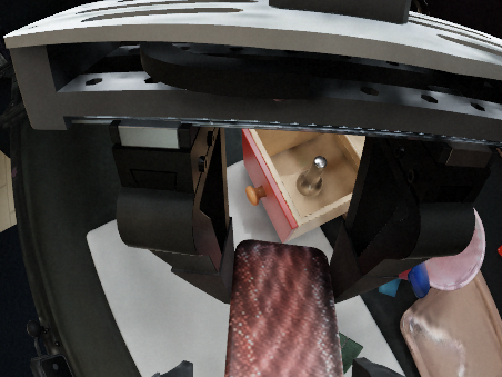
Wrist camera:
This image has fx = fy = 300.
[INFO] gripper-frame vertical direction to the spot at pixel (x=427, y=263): down
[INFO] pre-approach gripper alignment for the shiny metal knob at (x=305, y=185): right 5 centimeters and up 2 centimeters
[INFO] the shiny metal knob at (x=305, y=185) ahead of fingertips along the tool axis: 25 centimeters
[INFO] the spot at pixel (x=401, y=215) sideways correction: right 19 centimeters
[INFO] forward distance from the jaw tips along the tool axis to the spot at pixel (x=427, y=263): 21 centimeters
